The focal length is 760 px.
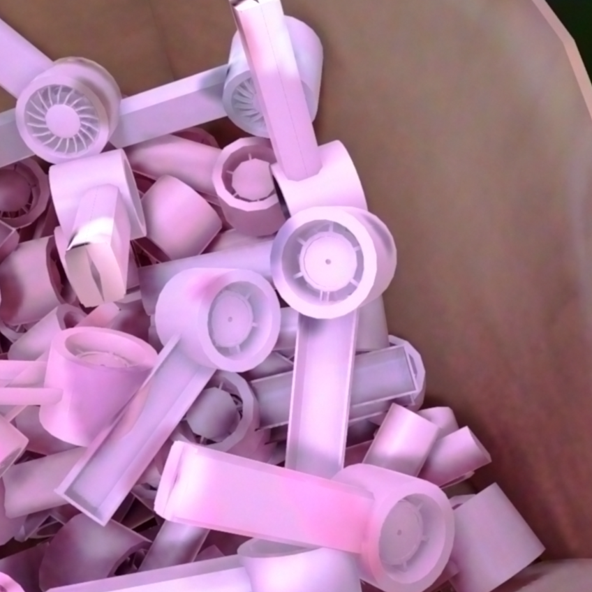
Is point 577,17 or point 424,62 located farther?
point 577,17

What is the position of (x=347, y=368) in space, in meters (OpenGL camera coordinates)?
(0.030, -0.043, -0.442)

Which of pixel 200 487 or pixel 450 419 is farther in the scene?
pixel 450 419

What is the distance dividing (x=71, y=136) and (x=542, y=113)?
29.8 centimetres

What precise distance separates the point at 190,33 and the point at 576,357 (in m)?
0.385

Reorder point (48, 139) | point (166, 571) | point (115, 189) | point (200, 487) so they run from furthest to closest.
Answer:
point (48, 139) → point (115, 189) → point (166, 571) → point (200, 487)

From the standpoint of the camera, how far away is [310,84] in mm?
468

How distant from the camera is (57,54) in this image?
0.595 meters

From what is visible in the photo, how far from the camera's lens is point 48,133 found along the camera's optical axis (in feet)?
1.687

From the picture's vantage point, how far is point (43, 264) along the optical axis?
0.547 metres

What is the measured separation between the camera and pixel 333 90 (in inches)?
20.59

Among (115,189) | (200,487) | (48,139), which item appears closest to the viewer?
(200,487)

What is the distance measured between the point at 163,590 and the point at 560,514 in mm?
235

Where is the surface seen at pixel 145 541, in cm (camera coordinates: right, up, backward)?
(-9.6, -15.7, -48.1)

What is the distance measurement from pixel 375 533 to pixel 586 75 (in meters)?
0.236

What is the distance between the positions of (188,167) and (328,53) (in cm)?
13.5

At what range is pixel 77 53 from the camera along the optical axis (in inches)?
23.55

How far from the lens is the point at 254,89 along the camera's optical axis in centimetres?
48.1

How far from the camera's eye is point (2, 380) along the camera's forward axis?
0.428m

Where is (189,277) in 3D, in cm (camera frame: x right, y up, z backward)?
(-6.4, 1.1, -45.6)

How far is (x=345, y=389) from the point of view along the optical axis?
0.444 meters

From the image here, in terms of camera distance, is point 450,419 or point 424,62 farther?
point 450,419

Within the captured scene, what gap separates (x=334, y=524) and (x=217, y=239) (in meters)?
0.306
